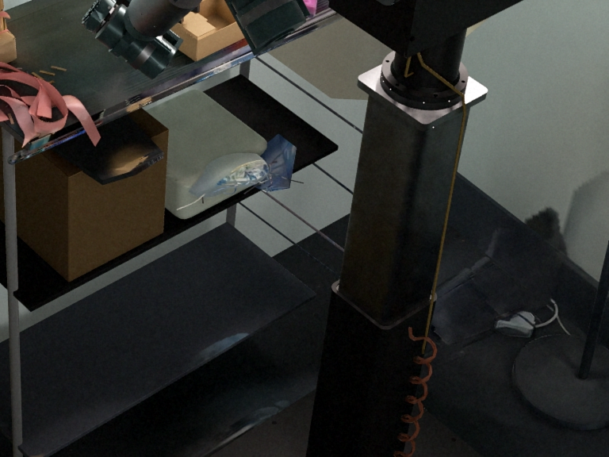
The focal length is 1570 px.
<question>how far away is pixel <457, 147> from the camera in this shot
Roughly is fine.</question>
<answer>About 2.5 m.</answer>
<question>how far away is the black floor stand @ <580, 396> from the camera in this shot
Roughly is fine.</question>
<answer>About 3.7 m.</answer>
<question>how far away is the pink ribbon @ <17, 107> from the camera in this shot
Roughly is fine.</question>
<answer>About 2.5 m.</answer>
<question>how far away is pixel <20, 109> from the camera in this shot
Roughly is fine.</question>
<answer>About 2.5 m.</answer>
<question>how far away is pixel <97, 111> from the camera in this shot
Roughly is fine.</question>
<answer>About 2.5 m.</answer>
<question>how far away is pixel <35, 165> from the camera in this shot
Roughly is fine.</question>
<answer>About 2.7 m.</answer>
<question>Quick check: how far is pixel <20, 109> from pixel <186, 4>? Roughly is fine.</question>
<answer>About 0.5 m.</answer>
